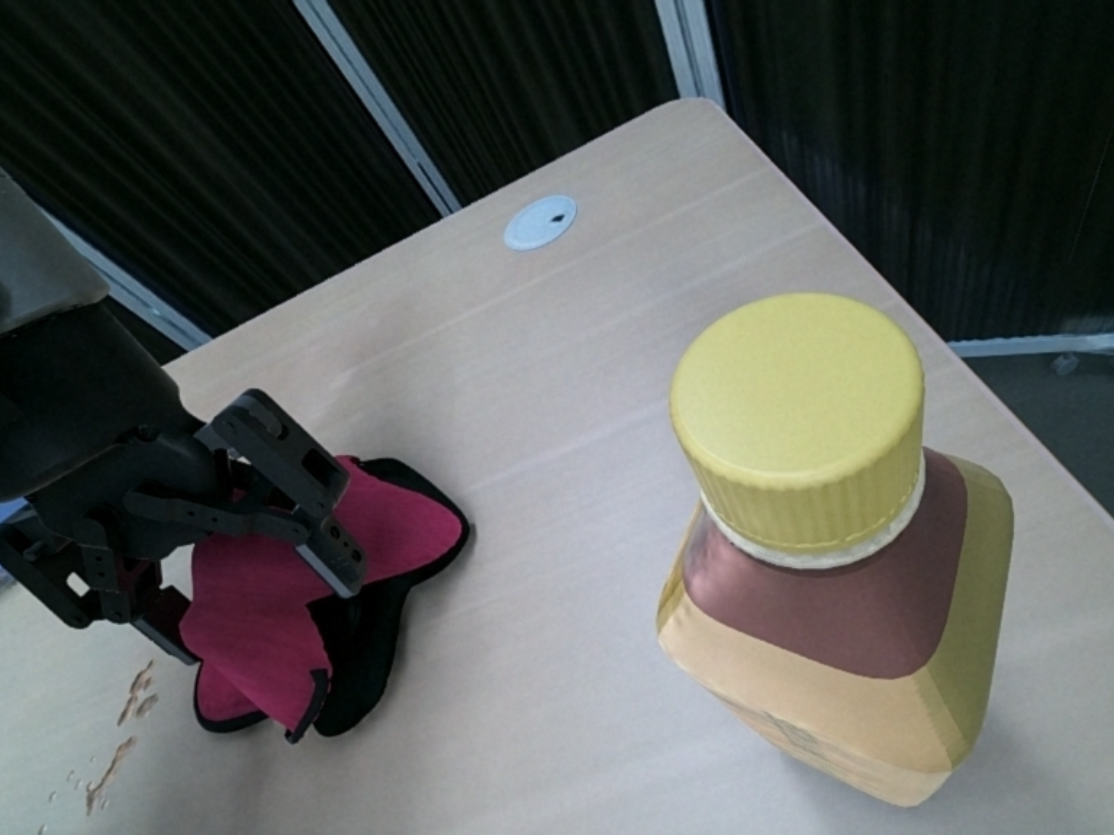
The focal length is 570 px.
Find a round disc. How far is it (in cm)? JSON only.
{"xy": [550, 212], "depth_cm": 52.8}
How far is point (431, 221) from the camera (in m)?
1.00
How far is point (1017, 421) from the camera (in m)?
0.27
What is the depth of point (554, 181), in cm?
56.2
